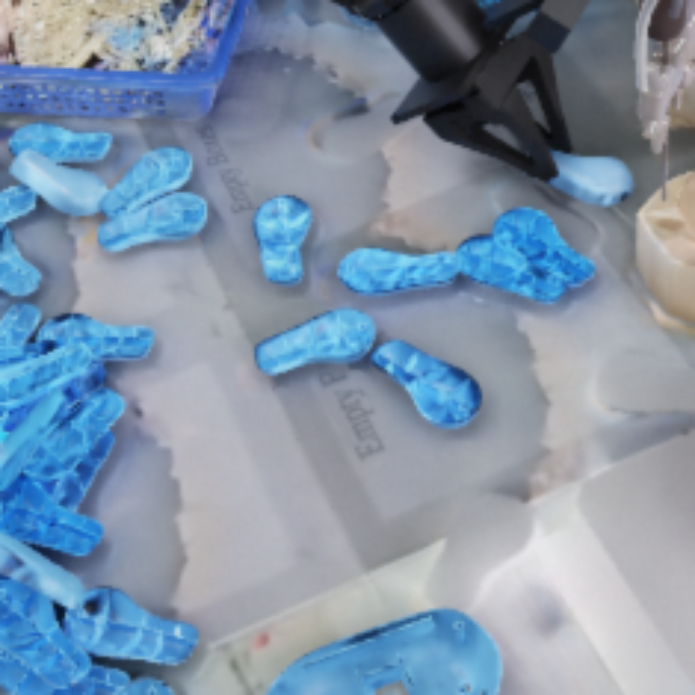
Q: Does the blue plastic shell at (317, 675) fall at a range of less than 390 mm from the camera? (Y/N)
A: N
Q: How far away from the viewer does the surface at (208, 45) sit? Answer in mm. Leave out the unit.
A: 1091
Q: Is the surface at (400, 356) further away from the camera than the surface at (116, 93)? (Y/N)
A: N
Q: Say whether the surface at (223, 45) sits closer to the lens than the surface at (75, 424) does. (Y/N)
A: N
